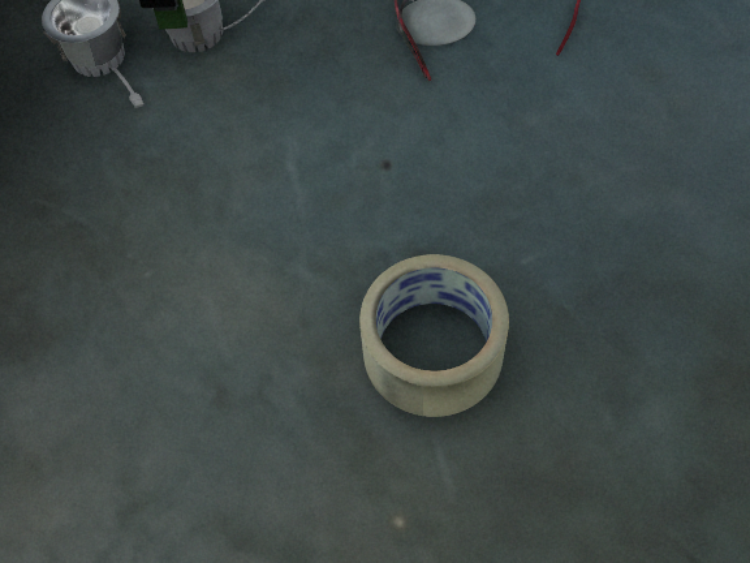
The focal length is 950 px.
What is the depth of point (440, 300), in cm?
68.8
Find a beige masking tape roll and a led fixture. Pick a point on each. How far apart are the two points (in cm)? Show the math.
Beige masking tape roll: pixel (421, 396), depth ≈ 62.2 cm
Led fixture: pixel (83, 31), depth ≈ 80.9 cm
Gap in the image plane ≈ 39.6 cm
Depth gap = 80.9 − 62.2 = 18.7 cm
Straight-line distance = √(gap in the image plane² + depth gap²) = √(39.6² + 18.7²) = 43.8 cm
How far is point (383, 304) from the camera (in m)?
0.653
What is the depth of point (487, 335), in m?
0.664
